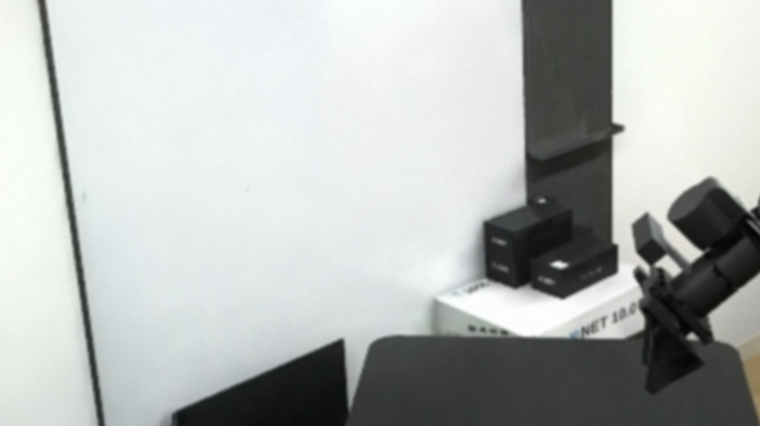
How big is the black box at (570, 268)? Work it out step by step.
Physical size ≈ 22.9 cm
Opposite edges: (530, 287), (617, 248)
Apparent size = sqrt((617 - 530)^2 + (287 - 248)^2) = 95 px
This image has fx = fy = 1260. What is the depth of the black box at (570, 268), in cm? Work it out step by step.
Distance from the camera = focal length * physical size / apparent size = 1260 * 22.9 / 95 = 303.7 cm
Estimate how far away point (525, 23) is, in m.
2.941
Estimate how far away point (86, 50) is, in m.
2.234
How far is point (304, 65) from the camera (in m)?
2.551
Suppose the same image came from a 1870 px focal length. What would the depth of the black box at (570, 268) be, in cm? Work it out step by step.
Distance from the camera = focal length * physical size / apparent size = 1870 * 22.9 / 95 = 450.8 cm
